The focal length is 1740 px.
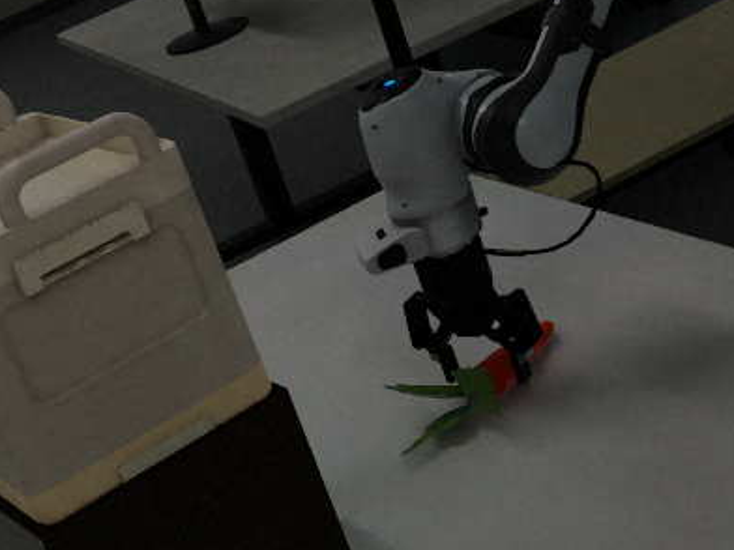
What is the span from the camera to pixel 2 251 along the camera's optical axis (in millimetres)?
1403

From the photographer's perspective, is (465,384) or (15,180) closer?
(15,180)

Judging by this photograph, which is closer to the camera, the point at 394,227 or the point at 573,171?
the point at 394,227

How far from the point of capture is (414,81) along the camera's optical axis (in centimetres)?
172.5

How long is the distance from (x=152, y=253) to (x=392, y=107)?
348mm

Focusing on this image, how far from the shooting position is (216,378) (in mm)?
1530

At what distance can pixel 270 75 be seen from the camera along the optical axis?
11.520 ft

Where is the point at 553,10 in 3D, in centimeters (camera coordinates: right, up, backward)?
(17.9, 25.5, -169.9)

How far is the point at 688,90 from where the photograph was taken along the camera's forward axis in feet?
8.97

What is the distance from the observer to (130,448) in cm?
149.5

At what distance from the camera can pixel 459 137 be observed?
175.5 cm

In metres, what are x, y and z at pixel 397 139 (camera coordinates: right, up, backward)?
(0.030, 0.133, -1.726)

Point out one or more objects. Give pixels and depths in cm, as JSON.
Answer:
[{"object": "dark brown box", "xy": [218, 511], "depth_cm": 155.0}, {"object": "cream container", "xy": [100, 322], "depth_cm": 146.3}, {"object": "carrot", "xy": [487, 391], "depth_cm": 178.2}]

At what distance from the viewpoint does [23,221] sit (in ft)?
4.62

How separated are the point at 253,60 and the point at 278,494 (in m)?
2.19

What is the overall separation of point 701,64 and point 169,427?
1563 mm

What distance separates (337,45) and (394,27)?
107.2 cm

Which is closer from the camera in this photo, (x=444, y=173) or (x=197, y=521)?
(x=197, y=521)
